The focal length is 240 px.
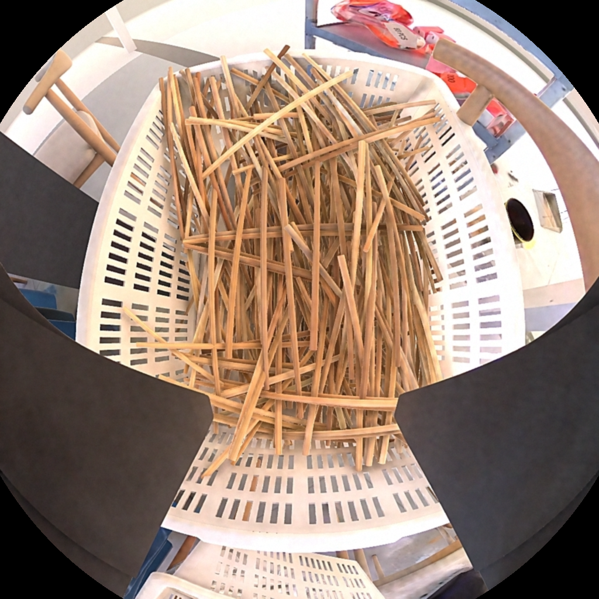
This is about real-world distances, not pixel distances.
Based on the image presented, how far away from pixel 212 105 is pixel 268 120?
0.434 feet

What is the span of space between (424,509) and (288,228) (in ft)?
0.993

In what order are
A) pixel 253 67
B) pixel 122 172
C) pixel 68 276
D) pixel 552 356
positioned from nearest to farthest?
pixel 552 356
pixel 122 172
pixel 253 67
pixel 68 276

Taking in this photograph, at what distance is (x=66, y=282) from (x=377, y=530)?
0.474 metres

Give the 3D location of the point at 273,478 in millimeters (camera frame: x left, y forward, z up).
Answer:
(27, 201, -187)

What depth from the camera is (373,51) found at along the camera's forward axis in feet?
1.529

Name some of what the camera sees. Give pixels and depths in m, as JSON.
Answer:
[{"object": "wooden chair", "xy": [466, 110], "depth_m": 0.159}, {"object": "red plastic bag", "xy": [393, 45], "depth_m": 0.470}]

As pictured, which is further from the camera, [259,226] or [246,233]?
[259,226]

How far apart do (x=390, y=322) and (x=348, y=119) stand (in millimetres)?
244

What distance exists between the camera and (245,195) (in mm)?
241

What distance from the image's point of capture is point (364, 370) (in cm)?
22.2

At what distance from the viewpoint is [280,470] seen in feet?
0.705

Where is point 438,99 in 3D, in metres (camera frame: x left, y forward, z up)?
(-0.179, 0.194, 0.258)

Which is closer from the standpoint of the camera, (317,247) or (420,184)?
(317,247)

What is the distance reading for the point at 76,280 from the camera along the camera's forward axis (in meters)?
0.255

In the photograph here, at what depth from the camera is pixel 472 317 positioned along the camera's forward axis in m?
0.196

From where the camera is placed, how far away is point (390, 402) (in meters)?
0.188

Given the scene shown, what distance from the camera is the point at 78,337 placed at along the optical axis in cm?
14.7
